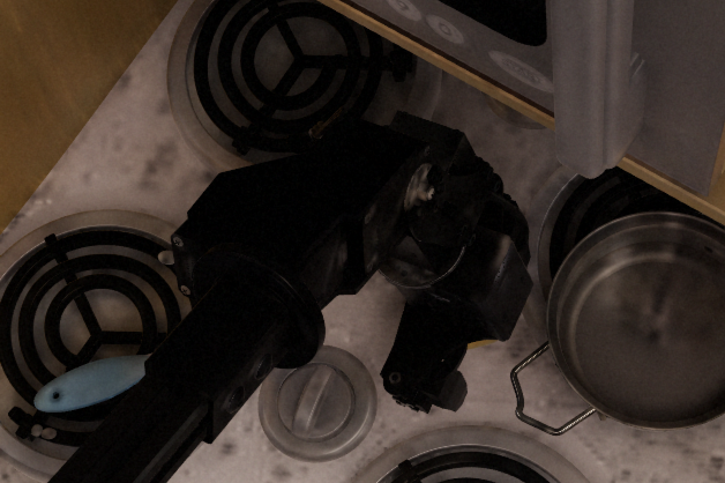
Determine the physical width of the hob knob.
~3.5 centimetres

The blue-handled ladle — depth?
~73.6 centimetres

